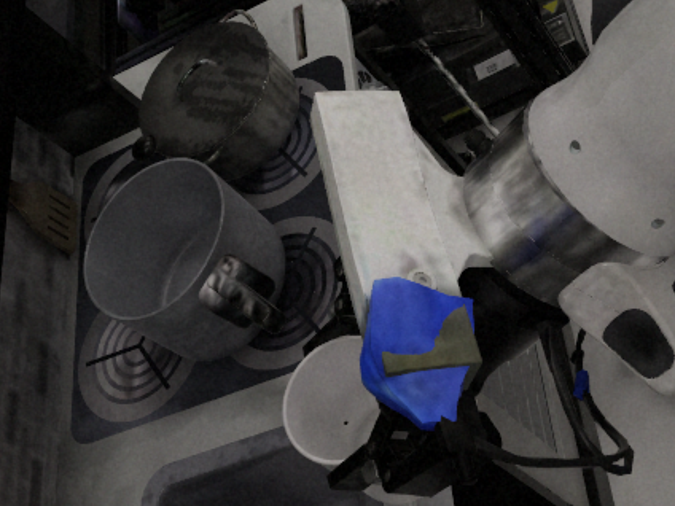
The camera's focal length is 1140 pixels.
### Please give distance of the wooden spatula @ x=45, y=202 from the gray pot @ x=214, y=288. Round it. Reply in plain English.
The segment joining the wooden spatula @ x=45, y=202 and the gray pot @ x=214, y=288 has a length of 26 cm.

### Estimate the camera's range to the gray pot @ x=214, y=288. Round it. Reply in plain English.
Relative to the camera, the gray pot @ x=214, y=288 sits at a depth of 73 cm.

### Say the depth of point x=615, y=139. Round it. Reply in plain English.
Looking through the camera, point x=615, y=139 is about 42 cm away.

